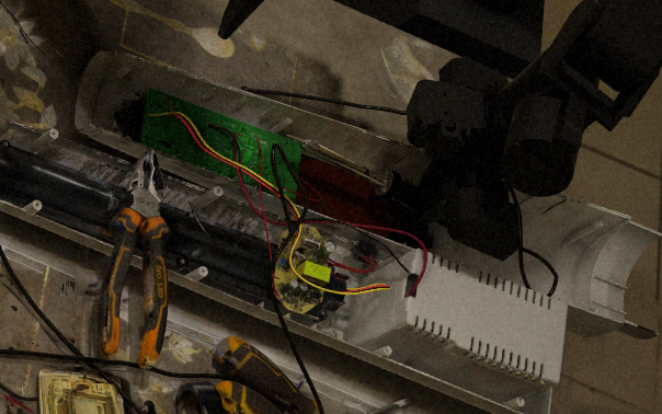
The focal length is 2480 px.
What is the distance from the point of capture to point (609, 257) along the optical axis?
7.314 ft

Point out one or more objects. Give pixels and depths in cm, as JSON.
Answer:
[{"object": "soldering iron", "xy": [388, 186], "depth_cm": 207.3}, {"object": "cream plastic housing", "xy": [68, 403], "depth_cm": 189.9}, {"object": "black tape roll", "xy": [210, 406], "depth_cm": 193.5}]

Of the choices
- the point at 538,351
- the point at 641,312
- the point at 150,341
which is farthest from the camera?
the point at 641,312

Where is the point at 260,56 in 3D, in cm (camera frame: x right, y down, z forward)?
(-6.1, -13.0, 213.8)

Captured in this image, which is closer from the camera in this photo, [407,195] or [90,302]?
[90,302]

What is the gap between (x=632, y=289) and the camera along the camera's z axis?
3317 millimetres

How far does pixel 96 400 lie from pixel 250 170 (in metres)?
0.233

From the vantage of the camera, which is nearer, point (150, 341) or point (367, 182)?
point (150, 341)

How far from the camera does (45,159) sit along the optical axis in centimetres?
194.4

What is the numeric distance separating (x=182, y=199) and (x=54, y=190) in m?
0.127

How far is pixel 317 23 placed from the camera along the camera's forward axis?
2.187 metres

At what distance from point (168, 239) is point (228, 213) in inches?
2.84

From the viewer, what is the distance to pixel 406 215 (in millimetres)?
2155

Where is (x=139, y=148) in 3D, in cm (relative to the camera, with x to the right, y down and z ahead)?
(-15.3, -4.7, 198.3)

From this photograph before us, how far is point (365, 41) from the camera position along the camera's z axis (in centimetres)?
221.2

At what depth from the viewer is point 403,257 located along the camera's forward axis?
203.7 cm

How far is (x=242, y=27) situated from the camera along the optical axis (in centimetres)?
213.8

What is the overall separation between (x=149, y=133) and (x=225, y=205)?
0.282 feet
